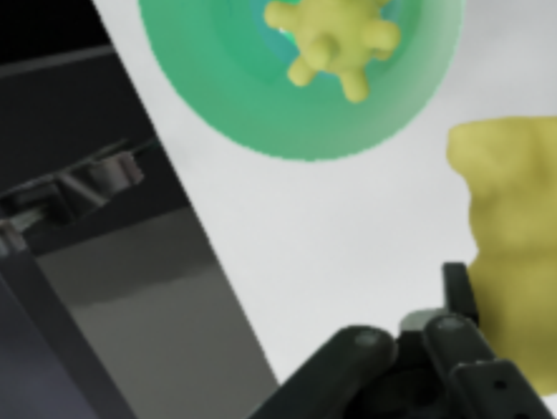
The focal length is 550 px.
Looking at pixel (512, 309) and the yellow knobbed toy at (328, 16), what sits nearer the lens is pixel (512, 309).
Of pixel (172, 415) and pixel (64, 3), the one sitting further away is pixel (172, 415).
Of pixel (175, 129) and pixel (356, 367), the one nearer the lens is pixel (356, 367).
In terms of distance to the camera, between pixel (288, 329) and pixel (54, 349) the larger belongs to pixel (288, 329).
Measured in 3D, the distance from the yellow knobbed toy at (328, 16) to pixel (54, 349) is 9.1 inches.
